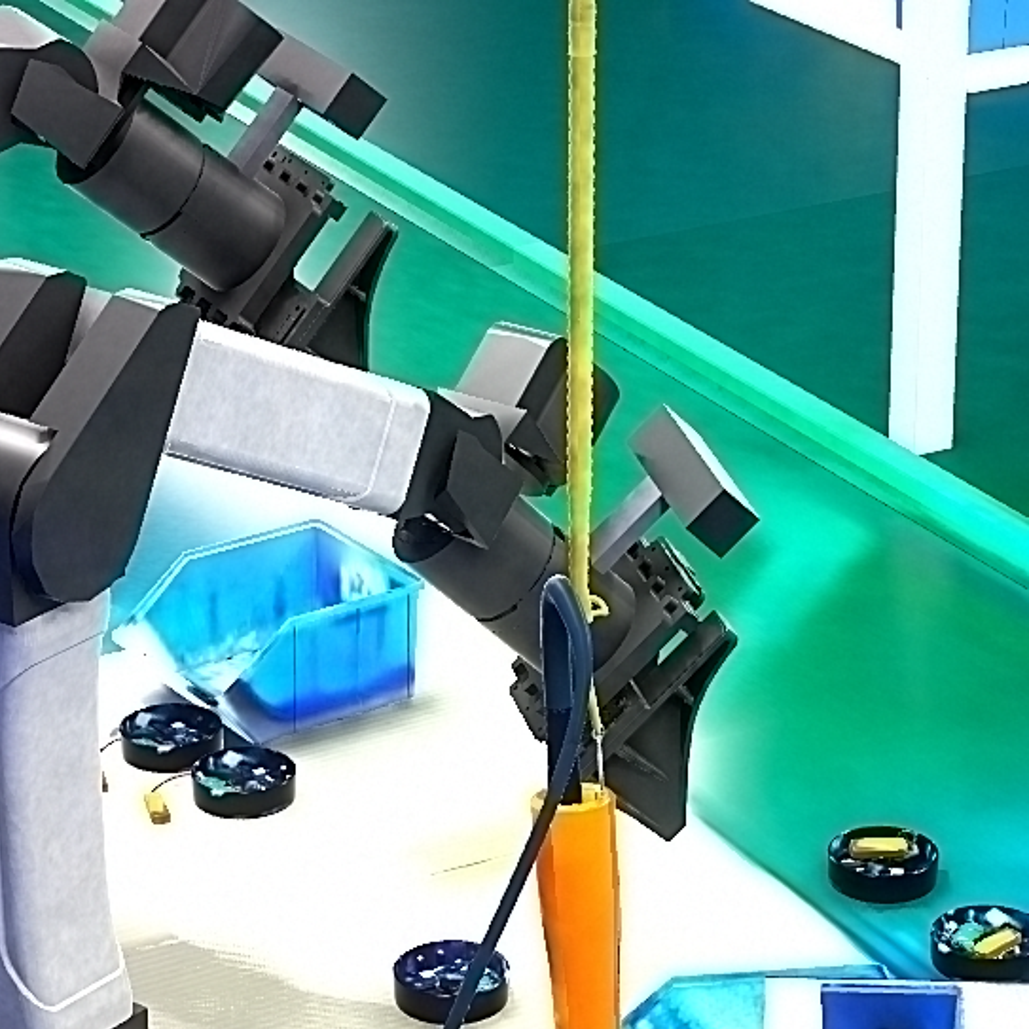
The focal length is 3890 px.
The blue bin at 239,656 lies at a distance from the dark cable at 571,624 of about 0.75 metres.
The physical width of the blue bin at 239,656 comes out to 0.16 metres.
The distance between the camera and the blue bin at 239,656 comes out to 2.26 metres.
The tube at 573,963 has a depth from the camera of 1.60 metres.
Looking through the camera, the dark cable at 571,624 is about 1.52 metres away.
